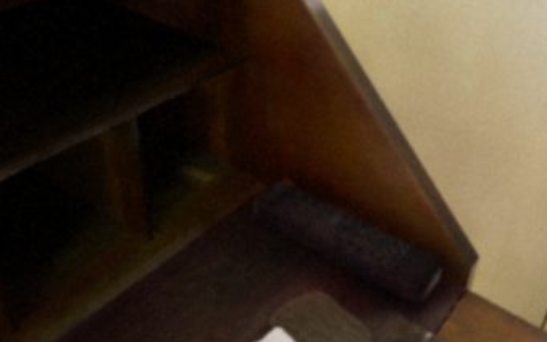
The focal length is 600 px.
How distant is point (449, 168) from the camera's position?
3.296 feet

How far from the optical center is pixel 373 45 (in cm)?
99.1

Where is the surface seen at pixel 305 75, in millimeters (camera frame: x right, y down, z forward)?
(28, -81, 502)

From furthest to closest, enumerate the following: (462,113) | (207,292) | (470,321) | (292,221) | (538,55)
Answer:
(462,113)
(538,55)
(292,221)
(207,292)
(470,321)

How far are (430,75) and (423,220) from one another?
510mm

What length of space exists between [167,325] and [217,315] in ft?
0.121

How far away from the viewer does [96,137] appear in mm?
507

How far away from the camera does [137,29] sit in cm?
57.1

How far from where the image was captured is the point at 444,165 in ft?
3.308

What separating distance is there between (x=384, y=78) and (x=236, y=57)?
0.530 m

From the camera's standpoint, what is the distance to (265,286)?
1.626 ft

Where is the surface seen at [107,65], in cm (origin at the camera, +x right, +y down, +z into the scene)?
(-13.4, -8.7, 51.2)

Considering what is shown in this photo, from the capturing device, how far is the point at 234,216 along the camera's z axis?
22.28 inches

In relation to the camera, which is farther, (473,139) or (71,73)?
(473,139)

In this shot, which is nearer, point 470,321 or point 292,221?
point 470,321

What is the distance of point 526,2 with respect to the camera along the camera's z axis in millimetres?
785

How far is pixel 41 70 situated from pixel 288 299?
0.267 metres

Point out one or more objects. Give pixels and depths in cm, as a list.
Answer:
- dark elongated bar [299, 210]: 54.1 cm
